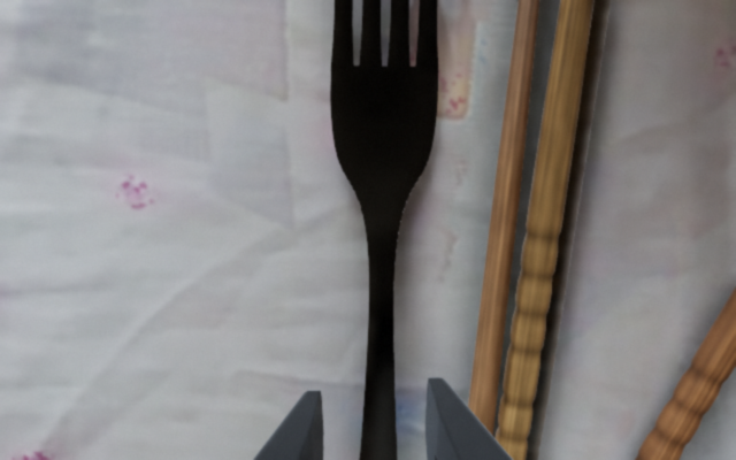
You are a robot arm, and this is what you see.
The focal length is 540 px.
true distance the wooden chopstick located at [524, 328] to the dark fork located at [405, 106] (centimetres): 5.7
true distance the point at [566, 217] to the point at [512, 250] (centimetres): 1.4
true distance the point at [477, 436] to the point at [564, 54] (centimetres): 7.7
